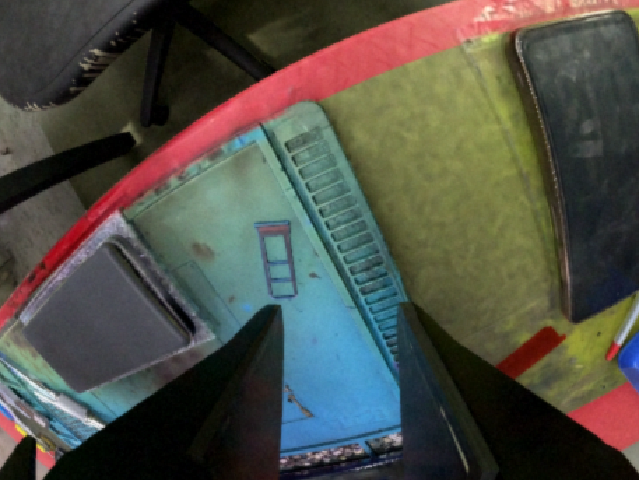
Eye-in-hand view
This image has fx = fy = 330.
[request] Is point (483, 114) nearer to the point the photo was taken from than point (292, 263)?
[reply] Yes.
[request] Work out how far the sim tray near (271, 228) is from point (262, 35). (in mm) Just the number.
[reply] 653
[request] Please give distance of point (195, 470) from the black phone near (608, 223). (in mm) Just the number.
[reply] 192
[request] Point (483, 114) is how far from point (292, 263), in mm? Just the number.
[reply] 111
